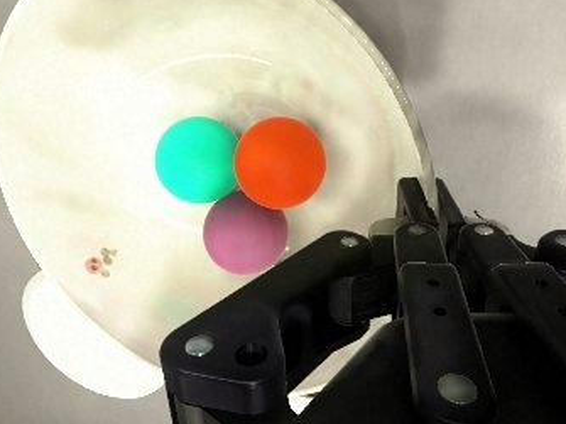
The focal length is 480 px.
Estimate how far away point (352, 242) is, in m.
0.12
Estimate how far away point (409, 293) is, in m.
0.10
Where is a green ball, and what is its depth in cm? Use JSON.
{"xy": [190, 141], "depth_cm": 20.2}
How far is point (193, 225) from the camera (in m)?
0.25
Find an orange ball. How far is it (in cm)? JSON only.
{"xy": [271, 178], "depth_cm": 19.0}
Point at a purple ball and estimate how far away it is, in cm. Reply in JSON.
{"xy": [237, 237], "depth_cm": 20.6}
